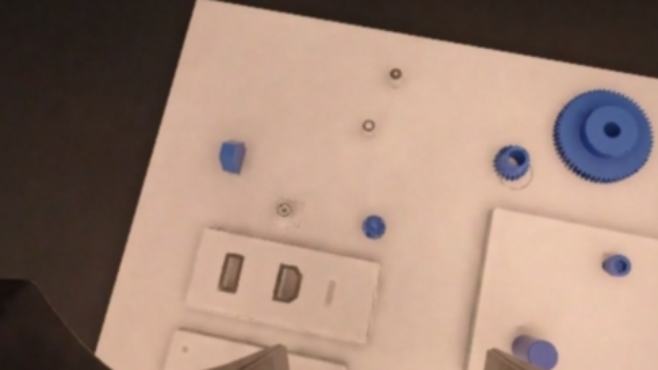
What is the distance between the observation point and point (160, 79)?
39.4 centimetres

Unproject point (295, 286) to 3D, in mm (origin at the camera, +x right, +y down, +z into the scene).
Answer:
(-20, 64, 341)

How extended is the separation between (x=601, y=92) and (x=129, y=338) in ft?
1.137

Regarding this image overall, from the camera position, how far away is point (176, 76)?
386mm

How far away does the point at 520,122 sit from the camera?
355 millimetres

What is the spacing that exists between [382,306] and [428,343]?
37mm

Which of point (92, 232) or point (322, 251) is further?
point (92, 232)

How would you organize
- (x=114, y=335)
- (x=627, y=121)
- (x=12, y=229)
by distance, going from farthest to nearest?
(x=12, y=229), (x=114, y=335), (x=627, y=121)

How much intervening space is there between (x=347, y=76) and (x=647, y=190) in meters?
0.215

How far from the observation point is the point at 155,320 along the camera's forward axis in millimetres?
355

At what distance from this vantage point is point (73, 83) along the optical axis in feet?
1.312

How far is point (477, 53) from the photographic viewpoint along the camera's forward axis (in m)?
0.368

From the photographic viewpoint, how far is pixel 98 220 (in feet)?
1.242

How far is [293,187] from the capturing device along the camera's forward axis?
1.190 feet

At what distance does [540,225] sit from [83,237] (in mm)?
302

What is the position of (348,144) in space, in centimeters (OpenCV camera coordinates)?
(1.4, -2.8, 36.5)

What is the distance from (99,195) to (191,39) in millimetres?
126

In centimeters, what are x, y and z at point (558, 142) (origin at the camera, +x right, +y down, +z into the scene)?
(15.1, -2.8, 34.3)

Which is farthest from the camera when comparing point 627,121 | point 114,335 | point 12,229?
point 12,229

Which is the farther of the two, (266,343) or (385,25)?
(385,25)

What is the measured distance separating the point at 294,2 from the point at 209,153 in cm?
12.8

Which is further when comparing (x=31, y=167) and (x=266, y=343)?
(x=31, y=167)

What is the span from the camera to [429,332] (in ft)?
1.102
